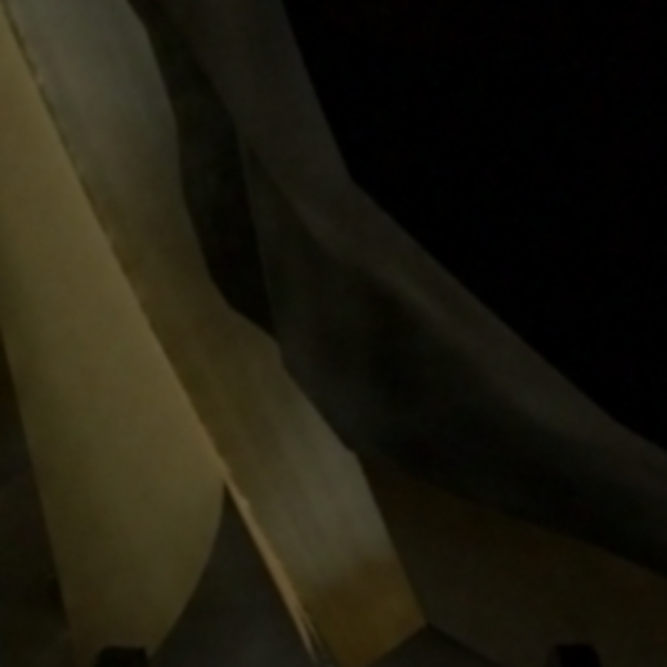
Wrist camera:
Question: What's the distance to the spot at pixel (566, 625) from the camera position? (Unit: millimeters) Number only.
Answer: 214

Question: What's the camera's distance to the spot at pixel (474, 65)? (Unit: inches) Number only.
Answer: 2.5

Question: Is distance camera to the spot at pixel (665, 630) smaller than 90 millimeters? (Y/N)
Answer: N.

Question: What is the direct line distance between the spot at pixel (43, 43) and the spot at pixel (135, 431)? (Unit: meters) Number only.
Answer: 0.096

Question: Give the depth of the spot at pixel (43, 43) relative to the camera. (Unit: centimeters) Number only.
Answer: 8.9

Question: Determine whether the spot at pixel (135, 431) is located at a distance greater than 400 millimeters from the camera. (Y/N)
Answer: N.

